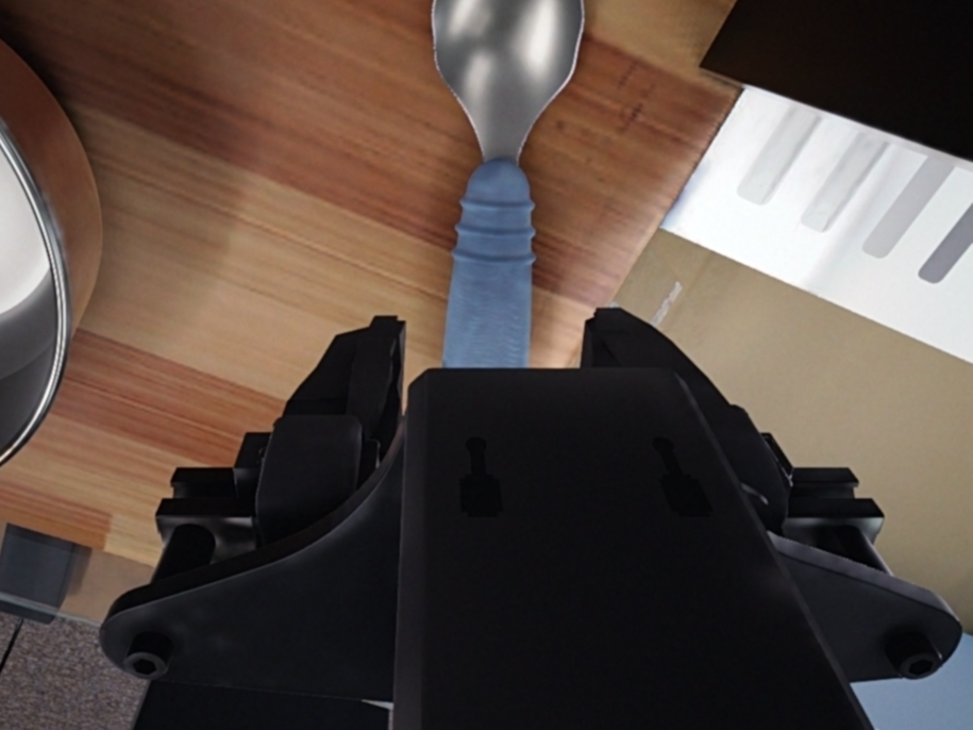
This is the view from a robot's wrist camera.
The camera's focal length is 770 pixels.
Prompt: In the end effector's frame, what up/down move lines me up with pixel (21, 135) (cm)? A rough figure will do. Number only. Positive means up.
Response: +4

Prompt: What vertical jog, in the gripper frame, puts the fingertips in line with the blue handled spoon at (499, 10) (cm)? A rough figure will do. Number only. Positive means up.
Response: +6

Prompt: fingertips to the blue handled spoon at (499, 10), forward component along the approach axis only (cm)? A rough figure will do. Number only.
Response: 5

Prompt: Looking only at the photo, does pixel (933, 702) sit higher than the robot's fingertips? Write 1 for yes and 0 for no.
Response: 0

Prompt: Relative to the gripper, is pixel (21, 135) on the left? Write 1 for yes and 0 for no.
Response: 1

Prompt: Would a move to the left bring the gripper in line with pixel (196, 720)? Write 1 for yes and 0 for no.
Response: 1

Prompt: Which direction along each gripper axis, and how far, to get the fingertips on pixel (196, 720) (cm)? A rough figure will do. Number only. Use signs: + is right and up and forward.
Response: -15, -35, +17

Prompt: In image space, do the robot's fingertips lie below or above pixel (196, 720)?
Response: above

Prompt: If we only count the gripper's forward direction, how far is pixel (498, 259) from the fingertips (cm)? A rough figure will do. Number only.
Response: 4

